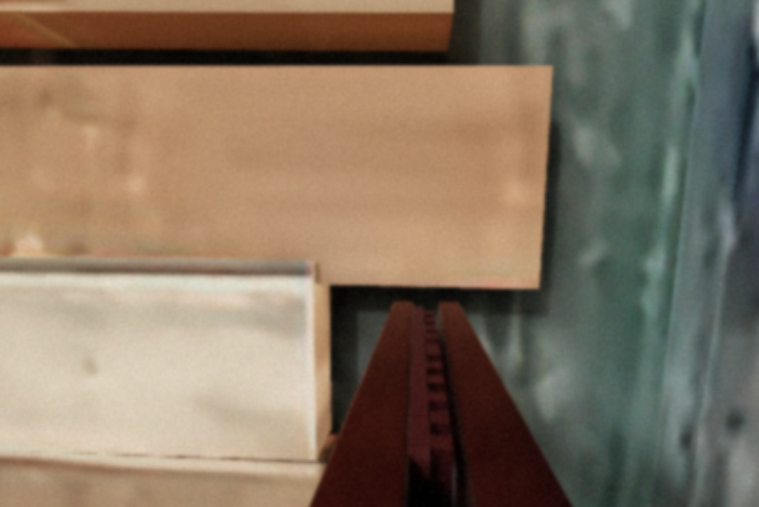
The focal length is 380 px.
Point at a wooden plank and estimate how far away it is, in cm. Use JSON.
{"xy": [155, 340], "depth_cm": 10.2}
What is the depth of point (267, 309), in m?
0.10
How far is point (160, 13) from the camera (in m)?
0.09
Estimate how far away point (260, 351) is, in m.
0.10
